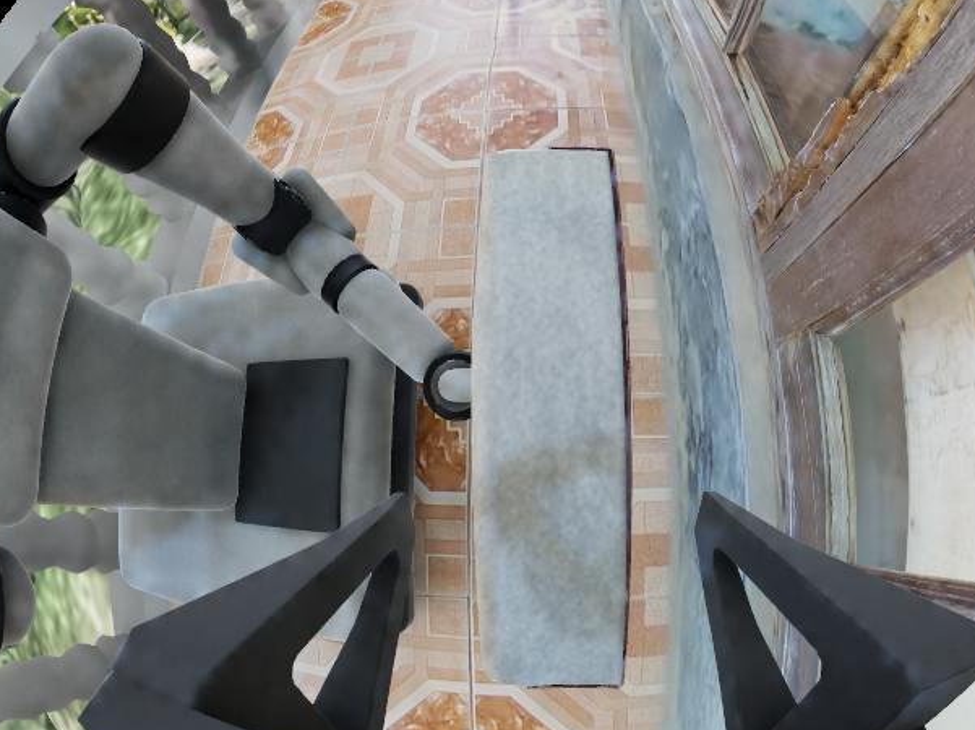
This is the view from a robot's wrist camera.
If the gripper moves 10 cm in the direction it points, is it still short of the surface at [894, 46], or not? Write 1 for yes and 0 for no.
=> 1
If the gripper moves 5.8 cm in the direction it points, is it still short of the surface at [85, 347], or not? Write 1 for yes and 0 for no.
=> 1
If the gripper moves 20 cm in the direction it points, is it still short of the surface at [132, 148], or not? Write 1 for yes and 0 for no.
=> 0
Tell me how to nudge the arm so it's aiming right at the surface at [132, 148]. In centimeters, please. Count right and up as positive.
=> -28.0, 14.2
